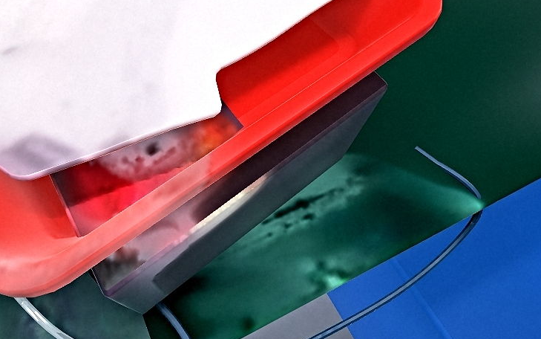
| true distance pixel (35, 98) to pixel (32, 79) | 0.4 in |
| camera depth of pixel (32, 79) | 5.2 in |
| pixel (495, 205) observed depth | 23.5 in |
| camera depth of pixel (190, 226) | 5.4 in |
